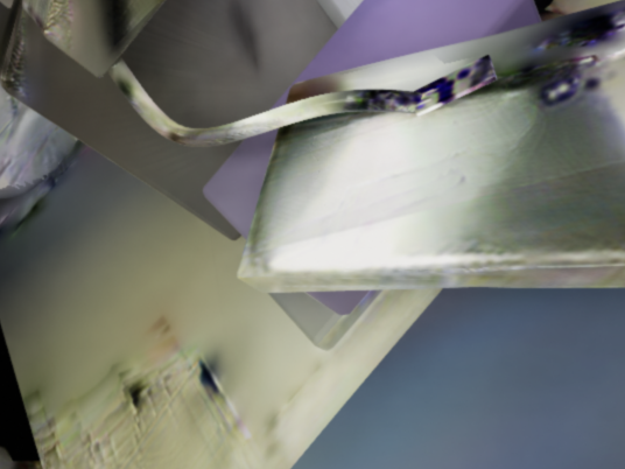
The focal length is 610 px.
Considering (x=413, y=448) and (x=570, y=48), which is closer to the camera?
(x=570, y=48)

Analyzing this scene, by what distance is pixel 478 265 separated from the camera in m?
0.24

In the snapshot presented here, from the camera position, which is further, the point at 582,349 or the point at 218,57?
the point at 218,57

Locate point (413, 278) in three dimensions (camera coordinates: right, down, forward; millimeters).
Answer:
(44, 19, 264)

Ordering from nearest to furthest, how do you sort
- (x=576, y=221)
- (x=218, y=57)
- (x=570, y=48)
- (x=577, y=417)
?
(x=576, y=221) < (x=570, y=48) < (x=577, y=417) < (x=218, y=57)

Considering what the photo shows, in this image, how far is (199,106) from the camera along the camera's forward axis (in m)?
0.39

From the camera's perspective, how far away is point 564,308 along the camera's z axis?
0.31 metres

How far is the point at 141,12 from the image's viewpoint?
11.58 inches

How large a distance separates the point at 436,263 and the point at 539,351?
9.8 centimetres

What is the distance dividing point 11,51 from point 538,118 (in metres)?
0.26

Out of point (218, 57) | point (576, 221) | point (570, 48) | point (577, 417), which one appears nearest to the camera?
point (576, 221)

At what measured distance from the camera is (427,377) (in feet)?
1.10

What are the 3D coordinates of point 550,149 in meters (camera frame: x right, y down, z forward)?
(0.097, -0.034, 0.247)

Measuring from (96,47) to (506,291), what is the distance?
245mm

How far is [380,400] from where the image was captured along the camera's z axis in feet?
1.12

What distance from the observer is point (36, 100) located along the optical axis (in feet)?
1.10

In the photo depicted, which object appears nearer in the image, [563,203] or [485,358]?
[563,203]

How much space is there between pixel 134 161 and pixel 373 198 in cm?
17.6

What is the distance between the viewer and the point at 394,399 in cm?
33.8

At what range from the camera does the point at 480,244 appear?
0.804 feet

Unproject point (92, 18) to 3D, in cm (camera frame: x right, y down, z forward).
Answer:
(-10.3, -10.1, 28.6)

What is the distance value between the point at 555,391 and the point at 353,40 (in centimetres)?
22.9

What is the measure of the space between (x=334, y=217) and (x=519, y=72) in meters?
0.11
